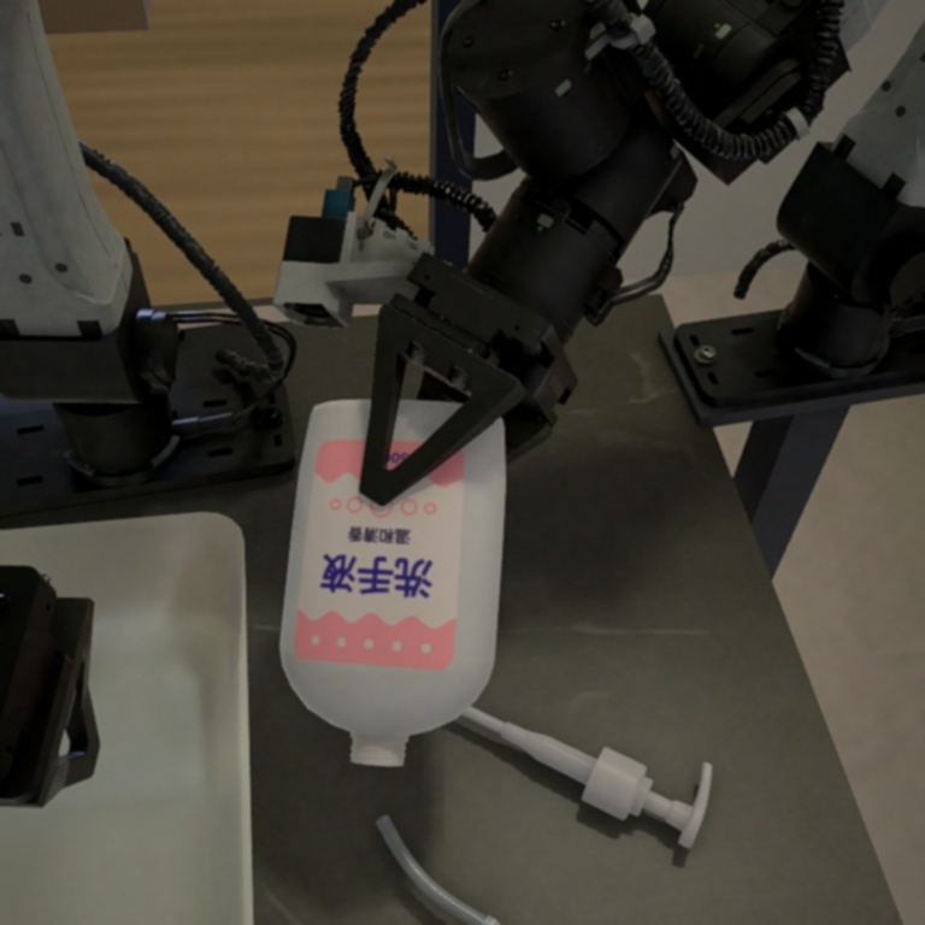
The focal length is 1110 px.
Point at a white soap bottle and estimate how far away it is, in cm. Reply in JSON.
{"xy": [413, 605], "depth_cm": 46.1}
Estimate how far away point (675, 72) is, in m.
0.450
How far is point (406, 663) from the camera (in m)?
0.457
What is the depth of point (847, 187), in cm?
62.3
